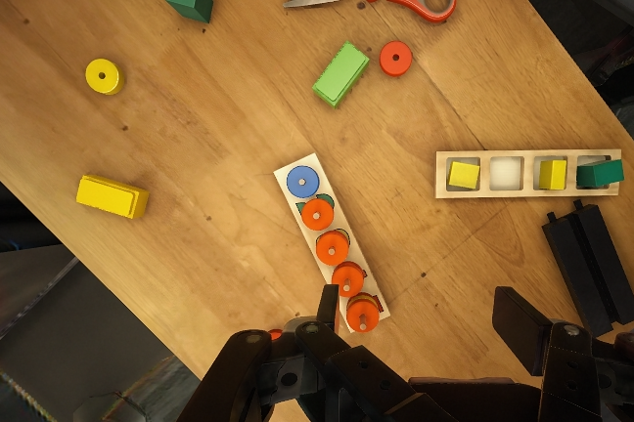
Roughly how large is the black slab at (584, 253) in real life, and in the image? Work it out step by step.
True span ≈ 15.1 cm
Edge pixels: (568, 213), (614, 322)
Apparent span = √((614 - 568)² + (322 - 213)²) = 118 px
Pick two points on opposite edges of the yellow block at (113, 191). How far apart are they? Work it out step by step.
True span ≈ 3.4 cm
Edge pixels: (108, 210), (116, 181)
Apparent span = √((116 - 108)² + (210 - 181)²) = 30 px
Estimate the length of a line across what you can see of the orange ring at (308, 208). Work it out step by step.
True span ≈ 3.6 cm
Edge pixels: (317, 198), (317, 230)
Apparent span = 230 - 198 = 32 px
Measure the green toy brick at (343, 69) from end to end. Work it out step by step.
True span ≈ 6.4 cm
Edge pixels: (322, 99), (359, 50)
Apparent span = √((359 - 322)² + (99 - 50)²) = 61 px
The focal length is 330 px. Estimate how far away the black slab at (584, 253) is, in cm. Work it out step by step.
Depth = focal length × true span / apparent span = 330 × 15.1 / 118 = 42.2 cm
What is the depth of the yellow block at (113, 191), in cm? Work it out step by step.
Depth = focal length × true span / apparent span = 330 × 3.4 / 30 = 37.4 cm
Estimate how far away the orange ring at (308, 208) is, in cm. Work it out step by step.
Depth = focal length × true span / apparent span = 330 × 3.6 / 32 = 37.1 cm
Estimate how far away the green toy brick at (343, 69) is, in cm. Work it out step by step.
Depth = focal length × true span / apparent span = 330 × 6.4 / 61 = 34.6 cm
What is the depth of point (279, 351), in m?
0.11
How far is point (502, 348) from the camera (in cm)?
41.4
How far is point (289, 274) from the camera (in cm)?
40.0
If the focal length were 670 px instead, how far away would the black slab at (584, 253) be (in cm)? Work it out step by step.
Depth = focal length × true span / apparent span = 670 × 15.1 / 118 = 85.7 cm
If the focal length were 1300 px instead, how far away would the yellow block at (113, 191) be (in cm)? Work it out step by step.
Depth = focal length × true span / apparent span = 1300 × 3.4 / 30 = 147.3 cm
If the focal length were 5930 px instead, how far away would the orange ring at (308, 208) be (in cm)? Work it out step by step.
Depth = focal length × true span / apparent span = 5930 × 3.6 / 32 = 667.1 cm
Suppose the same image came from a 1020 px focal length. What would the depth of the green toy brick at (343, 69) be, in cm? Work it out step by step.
Depth = focal length × true span / apparent span = 1020 × 6.4 / 61 = 107.0 cm
